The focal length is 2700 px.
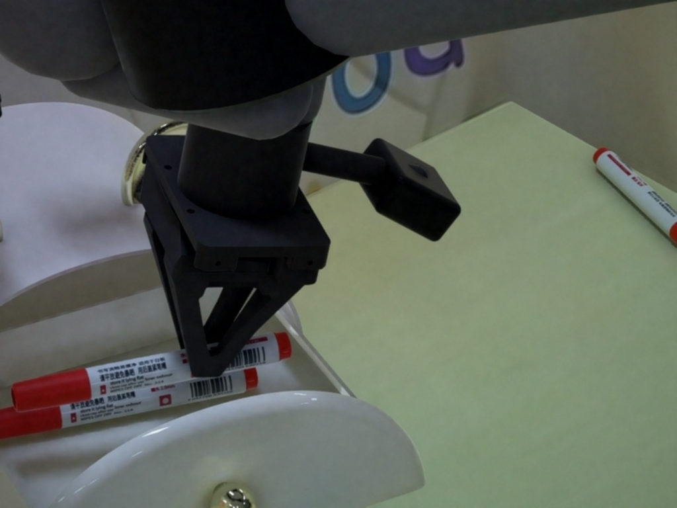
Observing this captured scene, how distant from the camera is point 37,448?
4.376 ft

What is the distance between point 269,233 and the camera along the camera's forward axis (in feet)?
4.085

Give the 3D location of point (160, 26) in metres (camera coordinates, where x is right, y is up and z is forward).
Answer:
(-0.058, 0.075, 0.885)

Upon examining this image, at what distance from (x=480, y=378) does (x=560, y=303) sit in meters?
0.096

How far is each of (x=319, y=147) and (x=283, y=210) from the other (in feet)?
0.121

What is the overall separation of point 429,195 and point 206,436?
16.1 centimetres

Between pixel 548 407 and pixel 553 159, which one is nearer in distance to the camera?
pixel 548 407

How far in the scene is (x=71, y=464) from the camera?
1323 millimetres

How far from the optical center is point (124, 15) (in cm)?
89.3

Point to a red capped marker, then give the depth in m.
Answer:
(175, 366), 1.313 m

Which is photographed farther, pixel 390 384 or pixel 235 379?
pixel 390 384

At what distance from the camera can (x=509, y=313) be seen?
1.706 metres

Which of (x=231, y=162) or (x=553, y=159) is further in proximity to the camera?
(x=553, y=159)

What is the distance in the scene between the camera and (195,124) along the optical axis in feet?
3.109

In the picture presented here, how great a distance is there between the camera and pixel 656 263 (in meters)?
1.752

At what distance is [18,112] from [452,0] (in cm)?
62.4

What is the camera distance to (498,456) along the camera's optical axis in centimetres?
158.5

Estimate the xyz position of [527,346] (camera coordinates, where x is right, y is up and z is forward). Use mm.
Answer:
(118, -58, 1676)
